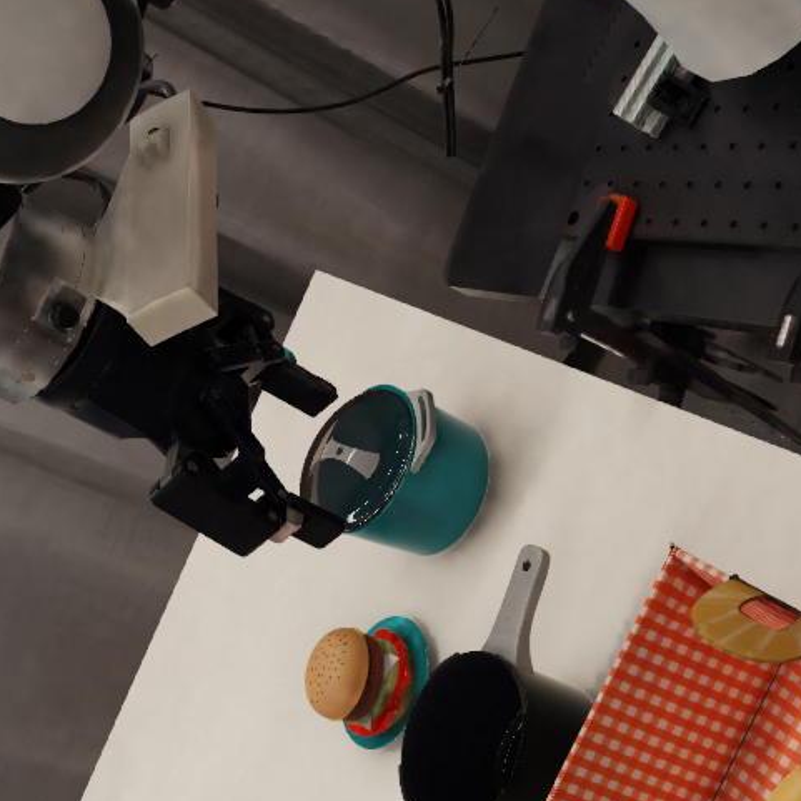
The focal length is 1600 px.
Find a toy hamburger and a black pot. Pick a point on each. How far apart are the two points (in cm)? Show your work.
Toy hamburger: at (342, 680), depth: about 112.4 cm
Black pot: at (485, 751), depth: about 105.8 cm
Difference across the image: about 10.6 cm
Depth difference = 112.4 - 105.8 = 6.6 cm
Total distance = sqrt(difference across the image^2 + depth difference^2) = sqrt(10.6^2 + 6.6^2) = 12.5 cm
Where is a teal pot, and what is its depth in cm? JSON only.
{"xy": [433, 520], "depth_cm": 113.7}
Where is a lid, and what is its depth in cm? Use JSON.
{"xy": [380, 437], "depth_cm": 113.5}
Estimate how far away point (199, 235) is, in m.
0.68
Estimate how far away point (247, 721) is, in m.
1.32
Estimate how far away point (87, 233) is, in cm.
72.4
